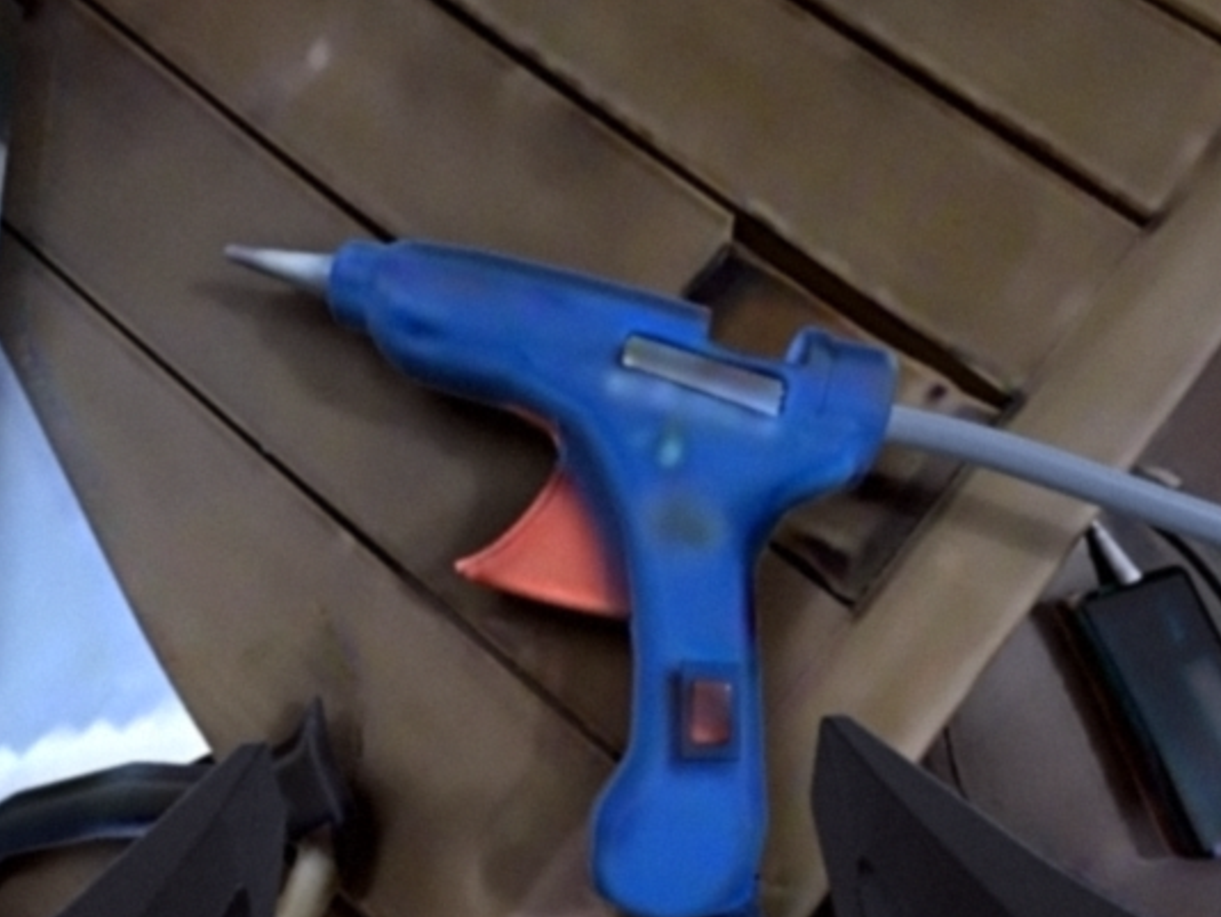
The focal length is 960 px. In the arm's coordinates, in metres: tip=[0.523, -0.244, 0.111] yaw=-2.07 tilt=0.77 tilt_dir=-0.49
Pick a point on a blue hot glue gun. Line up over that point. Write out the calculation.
Blue hot glue gun: pixel (554, 344)
Where the gripper would land: (544, 756)
Error right in the image ≈ 0.005 m
Error up in the image ≈ 0.069 m
Image right, in the arm's axes = (cos(yaw), sin(yaw)) = (cos(-2.07), sin(-2.07)) = (-0.479, -0.878)
Image up, in the arm's axes = (-sin(yaw), cos(yaw)) = (0.878, -0.479)
Move = error right * image right + error up * image up = 0.005 * (-0.479, -0.878) + 0.069 * (0.878, -0.479) = (0.058, -0.037) m
Target = tip + move = (0.523, -0.244) + (0.058, -0.037) = (0.581, -0.281) m
Length of the move = sqrt(0.058^2 + (-0.037)^2) = 0.069 m
Lined up before the move (within 0.02 m)? 0.069 >= 0.02, so no
